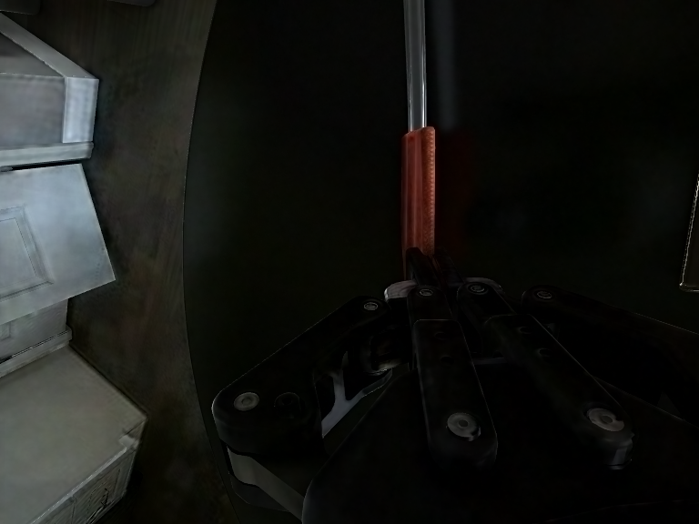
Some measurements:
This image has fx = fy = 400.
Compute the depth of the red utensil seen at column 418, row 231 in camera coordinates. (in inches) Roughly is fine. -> ~6 inches
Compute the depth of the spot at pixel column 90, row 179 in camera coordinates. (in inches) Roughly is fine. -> ~58 inches
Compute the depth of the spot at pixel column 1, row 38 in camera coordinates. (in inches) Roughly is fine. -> ~49 inches
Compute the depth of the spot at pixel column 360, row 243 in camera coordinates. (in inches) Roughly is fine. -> ~9 inches
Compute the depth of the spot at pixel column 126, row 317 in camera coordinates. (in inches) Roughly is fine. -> ~66 inches
